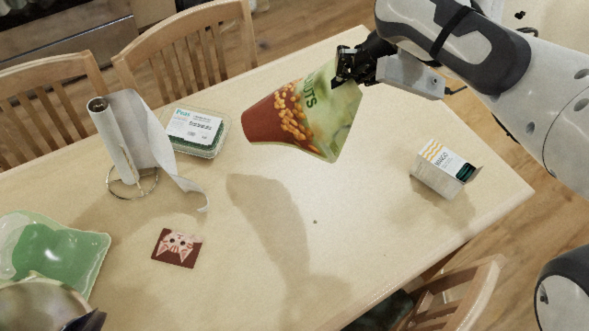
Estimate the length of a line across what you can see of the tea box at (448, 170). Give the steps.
Physical size ≈ 13.5 cm
Edges: (420, 151), (467, 183)
Size in pixels = √((467 − 420)² + (183 − 151)²) = 57 px
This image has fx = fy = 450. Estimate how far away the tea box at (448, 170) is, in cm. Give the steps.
Distance from the camera = focal length × physical size / size in pixels = 450 × 13.5 / 57 = 106.6 cm
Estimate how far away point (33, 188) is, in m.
1.098
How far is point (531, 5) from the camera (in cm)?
233.7
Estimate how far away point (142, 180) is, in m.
1.131
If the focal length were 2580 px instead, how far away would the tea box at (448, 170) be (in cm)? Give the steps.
Distance from the camera = focal length × physical size / size in pixels = 2580 × 13.5 / 57 = 611.1 cm
